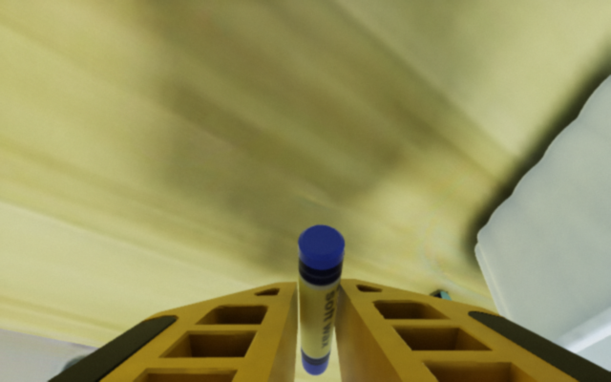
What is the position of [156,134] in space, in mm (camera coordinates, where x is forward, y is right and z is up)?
(104, -55, 21)

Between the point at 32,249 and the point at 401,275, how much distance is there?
19.5 cm

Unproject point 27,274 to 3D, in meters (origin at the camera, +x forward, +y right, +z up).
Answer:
(0.156, -0.153, -0.046)

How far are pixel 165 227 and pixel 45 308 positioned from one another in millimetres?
122

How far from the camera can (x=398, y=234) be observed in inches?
5.56

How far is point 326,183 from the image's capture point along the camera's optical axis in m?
0.120

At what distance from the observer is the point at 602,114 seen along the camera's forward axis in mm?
90

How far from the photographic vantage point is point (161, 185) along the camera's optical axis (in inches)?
4.67

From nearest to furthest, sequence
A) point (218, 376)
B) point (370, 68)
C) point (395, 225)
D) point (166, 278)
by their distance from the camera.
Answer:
point (218, 376) < point (370, 68) < point (395, 225) < point (166, 278)

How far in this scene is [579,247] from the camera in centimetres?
8.8

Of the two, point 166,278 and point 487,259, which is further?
point 166,278

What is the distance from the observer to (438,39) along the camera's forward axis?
0.086 meters

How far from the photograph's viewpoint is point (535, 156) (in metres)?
0.113

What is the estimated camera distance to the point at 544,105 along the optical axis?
0.100 m

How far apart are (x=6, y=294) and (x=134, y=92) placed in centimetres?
17.0

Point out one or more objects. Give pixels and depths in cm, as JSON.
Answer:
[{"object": "bright blue crayon", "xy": [324, 240], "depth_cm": 6.0}]

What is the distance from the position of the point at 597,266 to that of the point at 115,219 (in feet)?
0.589
